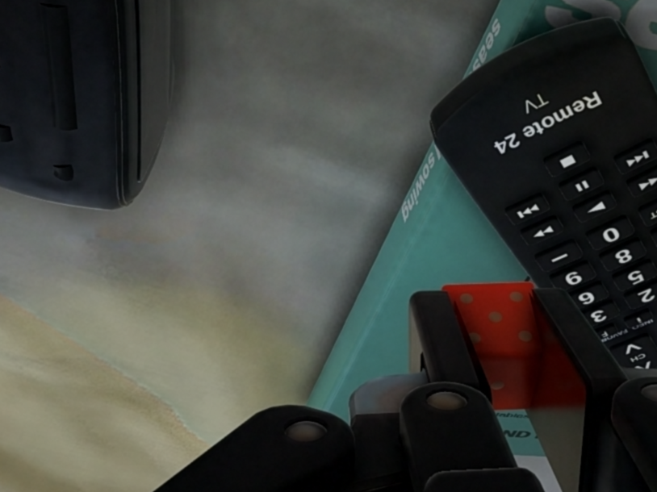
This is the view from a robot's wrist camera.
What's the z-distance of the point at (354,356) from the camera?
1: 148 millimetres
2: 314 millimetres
2
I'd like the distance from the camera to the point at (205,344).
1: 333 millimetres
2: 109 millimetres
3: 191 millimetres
1
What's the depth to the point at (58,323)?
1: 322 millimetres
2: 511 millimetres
1
